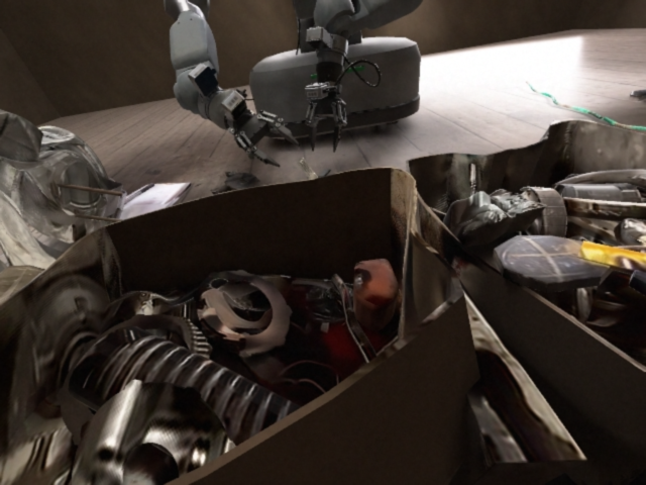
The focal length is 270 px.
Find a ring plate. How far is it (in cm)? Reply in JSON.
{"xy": [277, 302], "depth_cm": 32.7}
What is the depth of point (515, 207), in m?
0.336
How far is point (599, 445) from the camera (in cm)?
18.5
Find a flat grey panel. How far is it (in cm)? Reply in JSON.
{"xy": [558, 261], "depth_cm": 20.4}
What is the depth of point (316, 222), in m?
0.330
